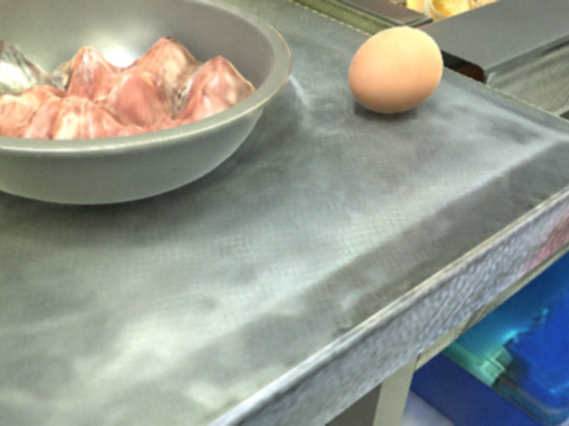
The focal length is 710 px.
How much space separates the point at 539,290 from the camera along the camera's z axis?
3.944 feet

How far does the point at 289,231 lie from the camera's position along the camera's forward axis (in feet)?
0.936

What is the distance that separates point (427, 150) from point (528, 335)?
856mm

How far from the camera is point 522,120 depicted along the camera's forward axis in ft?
1.251

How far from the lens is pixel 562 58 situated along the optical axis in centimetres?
48.5

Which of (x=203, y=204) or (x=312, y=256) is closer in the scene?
(x=312, y=256)

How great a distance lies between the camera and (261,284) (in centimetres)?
25.8

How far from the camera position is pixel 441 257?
0.279m

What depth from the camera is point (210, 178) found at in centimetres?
31.3

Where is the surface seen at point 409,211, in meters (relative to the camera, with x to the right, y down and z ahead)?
(0.054, -0.001, 0.303)

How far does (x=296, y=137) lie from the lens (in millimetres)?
348

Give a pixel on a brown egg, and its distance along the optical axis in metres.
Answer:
[378, 65], 0.346 metres

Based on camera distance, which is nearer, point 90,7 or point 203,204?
point 203,204

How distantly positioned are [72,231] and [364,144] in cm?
14.7

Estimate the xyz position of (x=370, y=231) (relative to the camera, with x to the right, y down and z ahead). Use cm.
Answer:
(3.5, 0.8, 28.9)

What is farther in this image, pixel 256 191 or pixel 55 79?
pixel 55 79

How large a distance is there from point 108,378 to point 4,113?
5.63 inches

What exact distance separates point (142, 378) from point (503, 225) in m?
0.165
